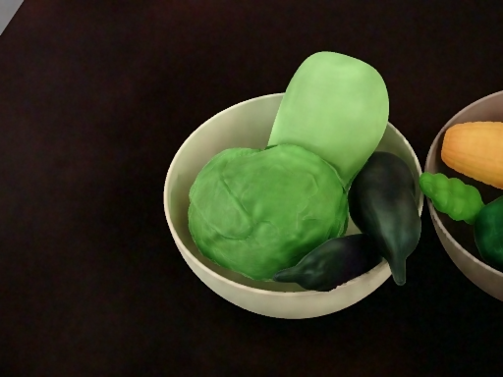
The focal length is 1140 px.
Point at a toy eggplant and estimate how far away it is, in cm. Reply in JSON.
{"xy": [390, 176], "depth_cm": 72.1}
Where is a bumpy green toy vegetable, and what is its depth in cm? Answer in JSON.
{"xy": [470, 204], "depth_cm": 72.7}
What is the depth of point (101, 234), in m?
0.81
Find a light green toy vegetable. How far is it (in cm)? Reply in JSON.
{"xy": [355, 105], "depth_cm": 71.5}
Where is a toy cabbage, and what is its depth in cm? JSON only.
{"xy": [237, 214], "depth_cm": 68.9}
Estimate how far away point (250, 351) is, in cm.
74.5
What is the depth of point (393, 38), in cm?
91.7
